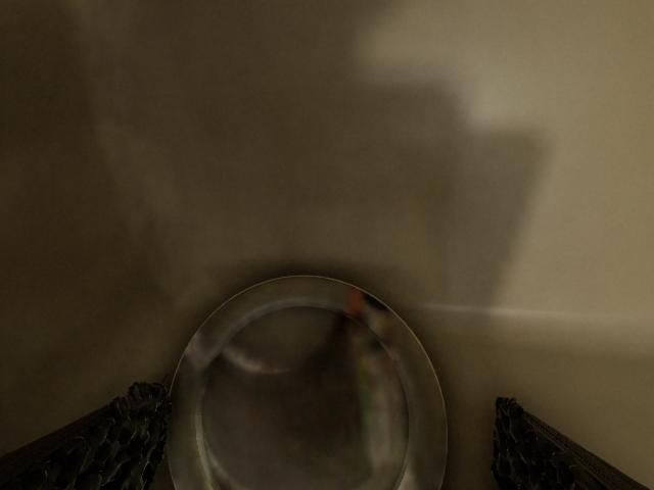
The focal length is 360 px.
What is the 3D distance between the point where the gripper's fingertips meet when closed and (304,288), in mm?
33

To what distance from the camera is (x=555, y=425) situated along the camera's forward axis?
97mm

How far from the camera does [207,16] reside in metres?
0.08

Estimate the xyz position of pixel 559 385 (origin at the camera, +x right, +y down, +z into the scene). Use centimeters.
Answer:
(6.7, 4.0, 10.3)

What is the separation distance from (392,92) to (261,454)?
0.315 feet

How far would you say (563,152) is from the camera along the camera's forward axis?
0.09 m

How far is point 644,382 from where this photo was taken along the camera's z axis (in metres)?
0.10

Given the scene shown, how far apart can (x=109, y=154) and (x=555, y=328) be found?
137 millimetres

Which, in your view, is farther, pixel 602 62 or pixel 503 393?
pixel 503 393

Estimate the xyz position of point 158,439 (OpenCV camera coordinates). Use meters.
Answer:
(-0.042, 0.049, 0.090)

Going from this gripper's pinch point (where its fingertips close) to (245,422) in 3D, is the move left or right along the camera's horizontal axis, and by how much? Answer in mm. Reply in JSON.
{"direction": "left", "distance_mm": 22}

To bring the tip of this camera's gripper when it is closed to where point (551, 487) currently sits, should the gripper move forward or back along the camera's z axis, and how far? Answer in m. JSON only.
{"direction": "back", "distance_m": 0.025}

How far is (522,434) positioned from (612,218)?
60 mm

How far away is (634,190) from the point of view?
0.09 metres

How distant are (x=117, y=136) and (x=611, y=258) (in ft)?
0.45

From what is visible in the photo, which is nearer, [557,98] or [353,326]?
[557,98]

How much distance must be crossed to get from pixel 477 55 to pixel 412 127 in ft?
0.07

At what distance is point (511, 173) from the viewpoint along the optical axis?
0.296ft

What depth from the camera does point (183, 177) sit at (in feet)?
0.33

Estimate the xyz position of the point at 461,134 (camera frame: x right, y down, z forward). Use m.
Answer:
(0.033, -0.027, 0.087)

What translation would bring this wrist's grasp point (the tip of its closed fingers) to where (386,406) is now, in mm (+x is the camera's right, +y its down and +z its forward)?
(16, -1, 1)

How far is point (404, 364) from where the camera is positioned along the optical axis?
0.09m

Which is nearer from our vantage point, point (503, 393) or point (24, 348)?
point (24, 348)

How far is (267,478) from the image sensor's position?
0.09 m

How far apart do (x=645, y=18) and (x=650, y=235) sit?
52 mm
